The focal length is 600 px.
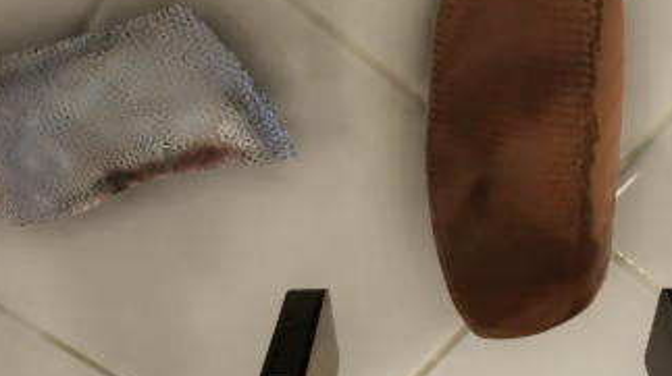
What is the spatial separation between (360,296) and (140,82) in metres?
0.069

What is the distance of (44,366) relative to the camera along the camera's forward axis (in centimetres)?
17.8

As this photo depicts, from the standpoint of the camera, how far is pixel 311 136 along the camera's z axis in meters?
0.140

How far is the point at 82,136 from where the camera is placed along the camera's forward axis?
0.139m

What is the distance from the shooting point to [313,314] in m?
0.100

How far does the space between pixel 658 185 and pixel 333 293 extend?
0.082 m

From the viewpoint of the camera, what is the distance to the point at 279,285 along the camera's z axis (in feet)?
0.509

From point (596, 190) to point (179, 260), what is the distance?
4.02 inches

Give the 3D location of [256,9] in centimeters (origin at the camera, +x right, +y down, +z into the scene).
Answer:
(-1.6, -3.8, 13.3)

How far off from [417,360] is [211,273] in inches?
2.22

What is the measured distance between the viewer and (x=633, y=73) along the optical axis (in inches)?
4.71

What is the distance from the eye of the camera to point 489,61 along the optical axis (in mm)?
109

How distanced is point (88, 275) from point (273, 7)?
83mm

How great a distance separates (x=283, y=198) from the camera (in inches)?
5.78

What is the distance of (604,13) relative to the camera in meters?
0.101

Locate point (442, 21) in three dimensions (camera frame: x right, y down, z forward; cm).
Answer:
(2.0, -3.2, 11.3)

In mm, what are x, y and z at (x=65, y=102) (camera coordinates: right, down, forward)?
(-54, -18, 138)
